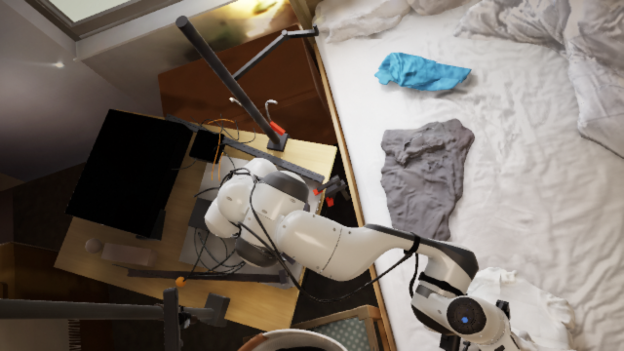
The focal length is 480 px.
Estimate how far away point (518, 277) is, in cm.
152.3
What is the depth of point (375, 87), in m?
1.896
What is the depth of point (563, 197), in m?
1.606
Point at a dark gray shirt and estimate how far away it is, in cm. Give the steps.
Pixel: (426, 208)
Opposite edges: (383, 165), (463, 183)
Apparent size = sqrt((463 - 383)^2 + (183 - 165)^2) = 82 px
Actual size: about 28.8 cm
Distance from the camera = focal length * actual size / apparent size = 480 * 28.8 / 82 = 168.6 cm
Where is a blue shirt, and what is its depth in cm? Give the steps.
Pixel: (398, 65)
Opposite edges: (379, 66), (464, 79)
Apparent size = sqrt((464 - 379)^2 + (79 - 66)^2) = 86 px
Actual size: about 32.4 cm
Distance from the camera = focal length * actual size / apparent size = 480 * 32.4 / 86 = 180.8 cm
